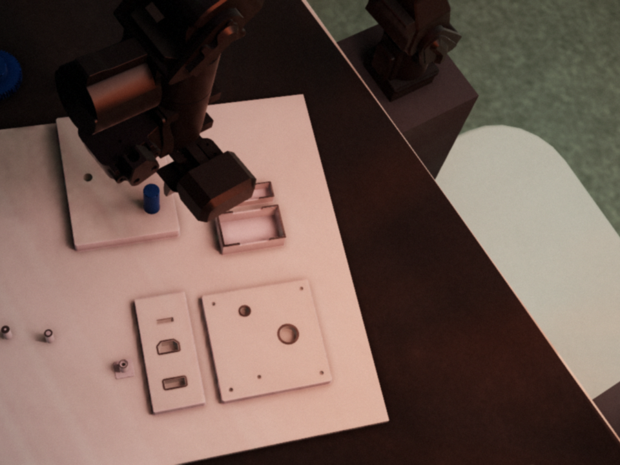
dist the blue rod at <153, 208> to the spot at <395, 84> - 32 centimetres.
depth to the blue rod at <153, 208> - 101 centimetres.
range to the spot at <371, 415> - 98 centimetres.
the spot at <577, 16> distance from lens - 236 centimetres.
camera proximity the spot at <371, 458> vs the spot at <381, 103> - The spot at <371, 458>.
